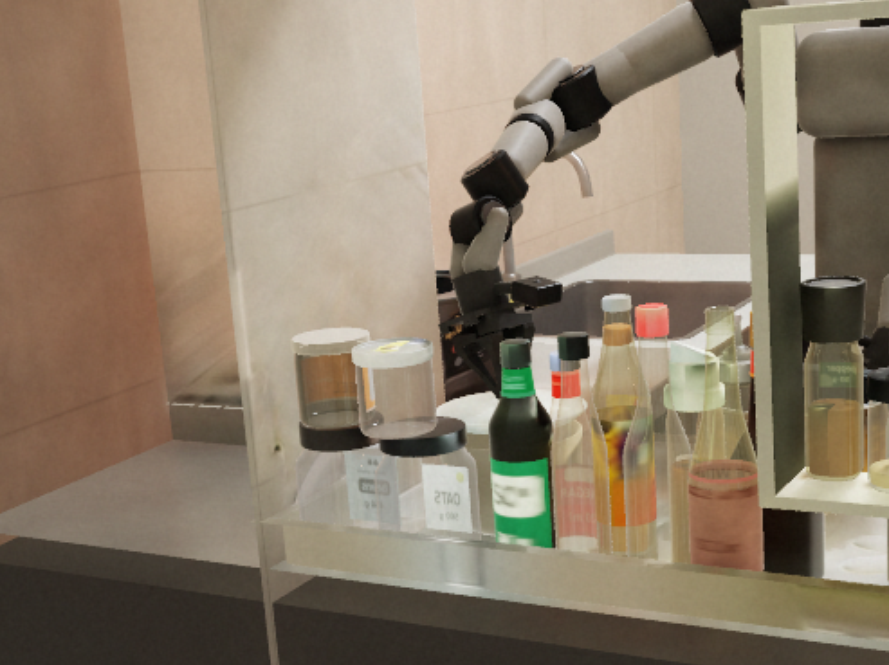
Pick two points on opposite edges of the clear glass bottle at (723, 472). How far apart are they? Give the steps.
Actual span ≈ 24.6 cm
Edges: (718, 306), (727, 567)
Span in the image = sqrt((727 - 718)^2 + (567 - 306)^2) = 261 px
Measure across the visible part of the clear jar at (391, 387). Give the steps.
Actual span ≈ 8.0 cm
Edges: (357, 390), (434, 385)
Span in the image = sqrt((434 - 357)^2 + (390 - 385)^2) = 77 px
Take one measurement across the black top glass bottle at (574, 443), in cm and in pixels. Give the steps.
Actual span ≈ 5.2 cm
Edges: (552, 445), (605, 442)
Span in the image = sqrt((605 - 552)^2 + (445 - 442)^2) = 53 px
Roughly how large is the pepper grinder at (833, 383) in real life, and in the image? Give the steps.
Actual span ≈ 18.5 cm
Edges: (833, 275), (833, 480)
Span in the image = 480 - 275 = 205 px
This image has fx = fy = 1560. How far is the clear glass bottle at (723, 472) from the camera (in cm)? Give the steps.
Depth = focal length * actual span / span in the image = 1560 * 24.6 / 261 = 147.0 cm
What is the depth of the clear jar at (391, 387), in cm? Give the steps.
Depth = focal length * actual span / span in the image = 1560 * 8.0 / 77 = 162.1 cm
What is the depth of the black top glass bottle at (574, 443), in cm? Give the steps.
Depth = focal length * actual span / span in the image = 1560 * 5.2 / 53 = 153.1 cm
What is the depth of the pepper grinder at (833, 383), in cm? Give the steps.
Depth = focal length * actual span / span in the image = 1560 * 18.5 / 205 = 140.8 cm
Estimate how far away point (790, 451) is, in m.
1.43
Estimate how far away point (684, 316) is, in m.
3.24
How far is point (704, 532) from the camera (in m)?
1.47
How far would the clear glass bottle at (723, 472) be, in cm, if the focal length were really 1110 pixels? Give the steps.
Depth = focal length * actual span / span in the image = 1110 * 24.6 / 261 = 104.6 cm
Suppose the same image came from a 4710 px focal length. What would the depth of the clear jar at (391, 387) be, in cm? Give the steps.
Depth = focal length * actual span / span in the image = 4710 * 8.0 / 77 = 489.4 cm
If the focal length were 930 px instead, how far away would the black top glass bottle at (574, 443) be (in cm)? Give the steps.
Depth = focal length * actual span / span in the image = 930 * 5.2 / 53 = 91.2 cm
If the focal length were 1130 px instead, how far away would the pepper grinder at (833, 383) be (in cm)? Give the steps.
Depth = focal length * actual span / span in the image = 1130 * 18.5 / 205 = 102.0 cm
